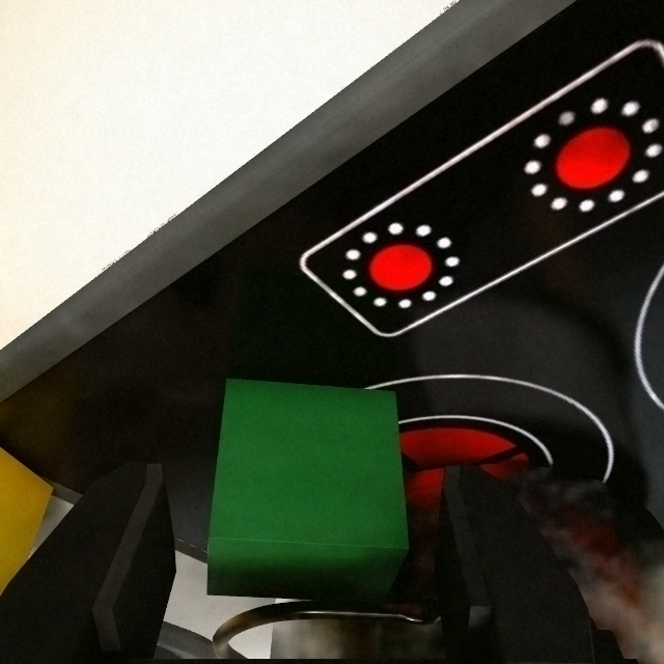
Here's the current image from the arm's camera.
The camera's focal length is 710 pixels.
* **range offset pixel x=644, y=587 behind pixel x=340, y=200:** 3.6 cm.
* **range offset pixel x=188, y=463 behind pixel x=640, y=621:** 3.1 cm.
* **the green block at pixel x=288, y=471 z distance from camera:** 14.0 cm.
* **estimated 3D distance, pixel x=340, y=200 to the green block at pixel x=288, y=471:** 5.5 cm.
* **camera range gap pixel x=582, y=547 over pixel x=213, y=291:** 2.2 cm.
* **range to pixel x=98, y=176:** 11.9 cm.
